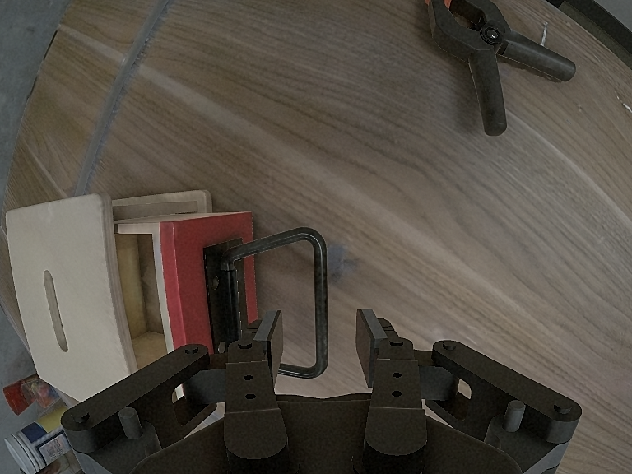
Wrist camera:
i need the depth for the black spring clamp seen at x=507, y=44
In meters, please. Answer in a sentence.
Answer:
In this image, the depth of the black spring clamp seen at x=507, y=44 is roughly 0.159 m.
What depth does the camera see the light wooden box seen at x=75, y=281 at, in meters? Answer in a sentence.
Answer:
The distance between the lens and the light wooden box seen at x=75, y=281 is 0.158 m.
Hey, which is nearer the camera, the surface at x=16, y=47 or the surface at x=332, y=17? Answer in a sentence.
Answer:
Of the surface at x=16, y=47 and the surface at x=332, y=17, the one in front from the camera's view is the surface at x=332, y=17.
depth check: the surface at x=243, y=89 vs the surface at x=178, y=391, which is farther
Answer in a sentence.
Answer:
Of the surface at x=243, y=89 and the surface at x=178, y=391, the camera is farther from the surface at x=243, y=89.
